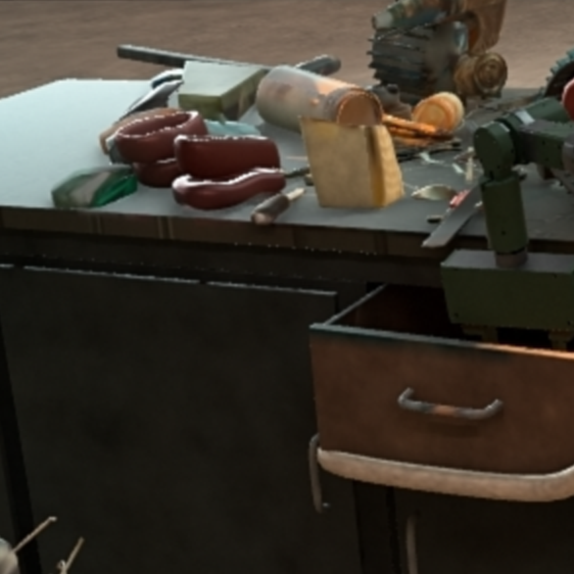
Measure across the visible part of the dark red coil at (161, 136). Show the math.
Physical size ≈ 12.8 cm
Endpoints: (117, 148), (205, 126)
Apparent size = √((205 − 117)² + (148 − 126)²) = 91 px
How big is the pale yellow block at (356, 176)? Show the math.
Physical size ≈ 10.5 cm
Endpoints: (344, 123), (363, 207)
Apparent size = √((363 − 344)² + (207 − 123)²) = 86 px
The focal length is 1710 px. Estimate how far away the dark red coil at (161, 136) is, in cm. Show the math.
Depth = focal length × physical size ÷ apparent size = 1710 × 12.8 ÷ 91 = 240.5 cm
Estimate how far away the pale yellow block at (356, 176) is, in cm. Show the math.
Depth = focal length × physical size ÷ apparent size = 1710 × 10.5 ÷ 86 = 208.8 cm
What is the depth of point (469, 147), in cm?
237.3
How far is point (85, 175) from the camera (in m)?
2.216
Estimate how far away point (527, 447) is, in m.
1.871
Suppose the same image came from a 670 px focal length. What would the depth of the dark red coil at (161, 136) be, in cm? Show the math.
Depth = focal length × physical size ÷ apparent size = 670 × 12.8 ÷ 91 = 94.2 cm
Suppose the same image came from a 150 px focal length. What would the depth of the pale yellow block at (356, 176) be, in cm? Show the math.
Depth = focal length × physical size ÷ apparent size = 150 × 10.5 ÷ 86 = 18.3 cm
